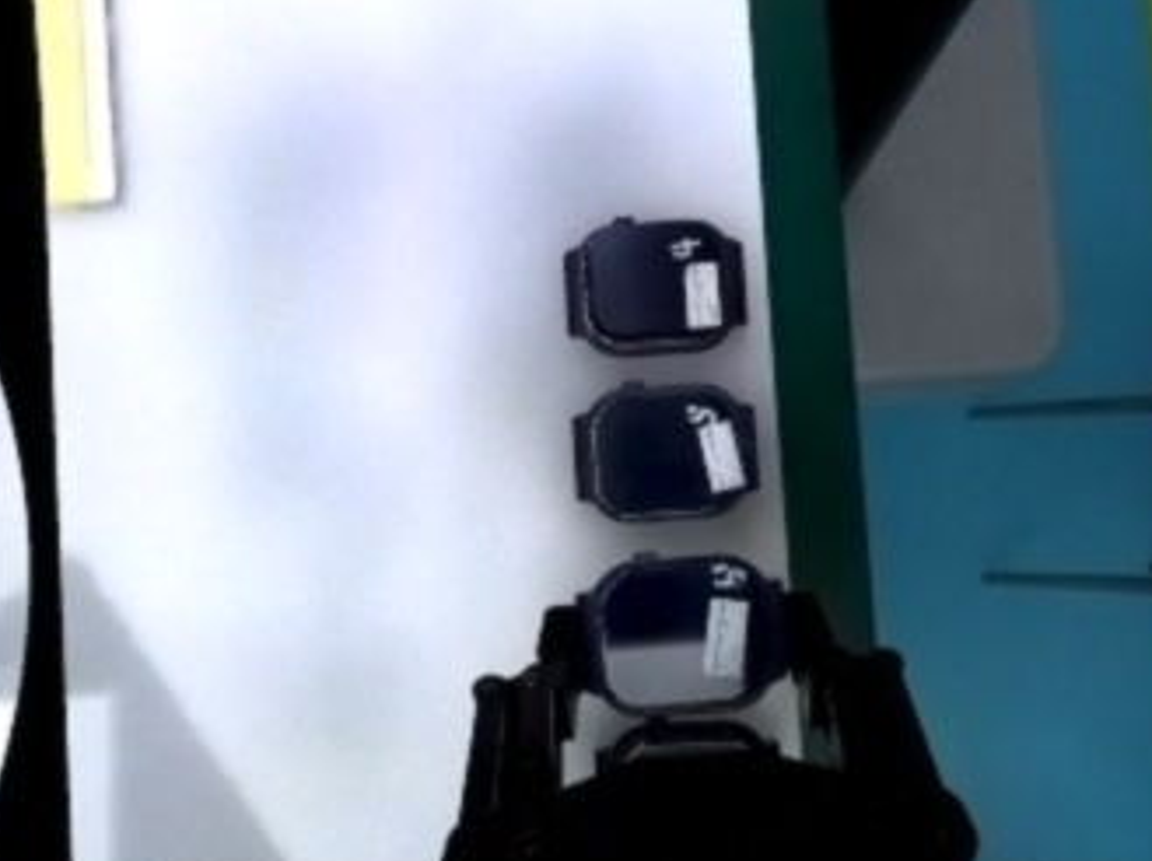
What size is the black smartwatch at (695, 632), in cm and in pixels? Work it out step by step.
Real span ~ 5.4 cm
Opposite edges: (582, 638), (784, 629)
Apparent span = sqrt((784 - 582)**2 + (638 - 629)**2) = 202 px
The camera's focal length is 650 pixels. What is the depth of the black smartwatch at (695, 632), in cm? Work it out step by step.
Depth = focal length * real span / apparent span = 650 * 5.4 / 202 = 17.4 cm
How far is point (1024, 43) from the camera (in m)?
0.717
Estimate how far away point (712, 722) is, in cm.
19.6
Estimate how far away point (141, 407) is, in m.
0.214
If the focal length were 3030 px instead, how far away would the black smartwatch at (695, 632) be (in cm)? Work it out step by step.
Depth = focal length * real span / apparent span = 3030 * 5.4 / 202 = 81.0 cm
